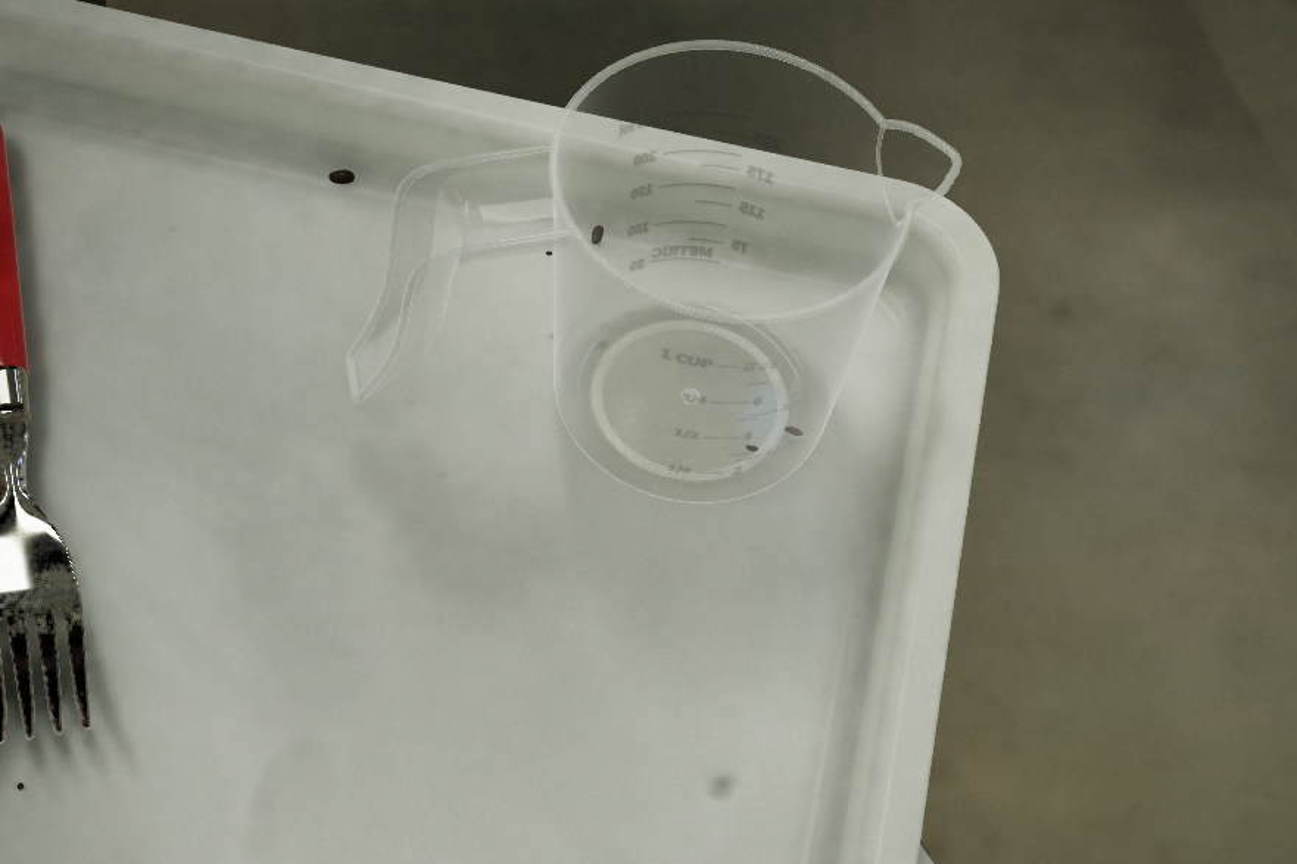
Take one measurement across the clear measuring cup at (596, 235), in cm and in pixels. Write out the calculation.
True size ≈ 10.7 cm
Edge pixels: (407, 176), (868, 320)
Apparent size = √((868 − 407)² + (320 − 176)²) = 483 px
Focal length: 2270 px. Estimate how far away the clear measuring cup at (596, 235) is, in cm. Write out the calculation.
Depth = focal length × true size ÷ apparent size = 2270 × 10.7 ÷ 483 = 50.3 cm
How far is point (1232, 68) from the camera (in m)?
1.746
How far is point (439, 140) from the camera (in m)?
0.592
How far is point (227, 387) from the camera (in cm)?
55.8
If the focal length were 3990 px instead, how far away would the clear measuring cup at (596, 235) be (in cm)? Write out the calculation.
Depth = focal length × true size ÷ apparent size = 3990 × 10.7 ÷ 483 = 88.4 cm
